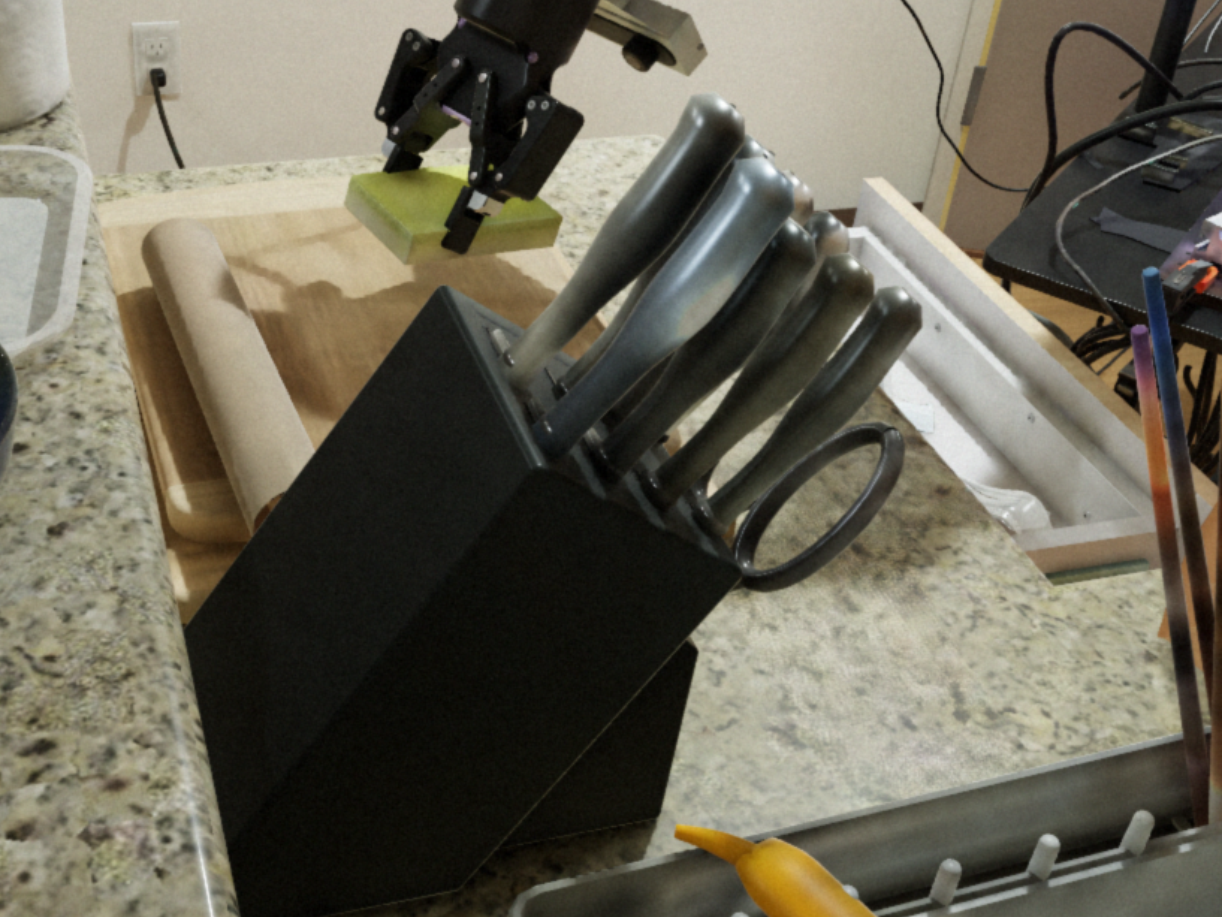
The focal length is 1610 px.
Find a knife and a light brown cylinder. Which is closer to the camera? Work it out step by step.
Knife: at (705, 277), depth ≈ 53.7 cm
Light brown cylinder: at (249, 374), depth ≈ 84.1 cm
Comparison: 53.7 < 84.1
Closer: knife
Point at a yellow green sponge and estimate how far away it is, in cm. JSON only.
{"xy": [419, 199], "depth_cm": 95.0}
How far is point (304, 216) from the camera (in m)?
1.08
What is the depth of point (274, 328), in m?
0.96
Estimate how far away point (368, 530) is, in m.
0.62
